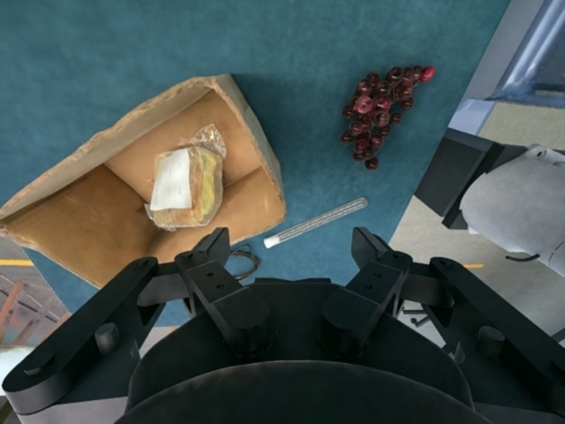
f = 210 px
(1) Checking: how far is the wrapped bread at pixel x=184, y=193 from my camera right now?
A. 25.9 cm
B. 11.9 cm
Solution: A. 25.9 cm
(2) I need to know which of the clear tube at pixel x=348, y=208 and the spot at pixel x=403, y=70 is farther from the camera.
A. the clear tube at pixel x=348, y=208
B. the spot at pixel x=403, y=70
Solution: A. the clear tube at pixel x=348, y=208
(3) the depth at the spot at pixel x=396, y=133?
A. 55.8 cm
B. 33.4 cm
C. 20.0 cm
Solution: B. 33.4 cm
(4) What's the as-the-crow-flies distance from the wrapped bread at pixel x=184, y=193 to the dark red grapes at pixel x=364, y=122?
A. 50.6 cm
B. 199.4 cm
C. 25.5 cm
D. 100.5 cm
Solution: C. 25.5 cm
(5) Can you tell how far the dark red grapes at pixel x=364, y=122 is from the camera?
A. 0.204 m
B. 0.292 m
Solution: B. 0.292 m
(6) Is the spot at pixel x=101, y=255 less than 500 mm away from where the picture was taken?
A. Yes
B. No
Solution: A. Yes
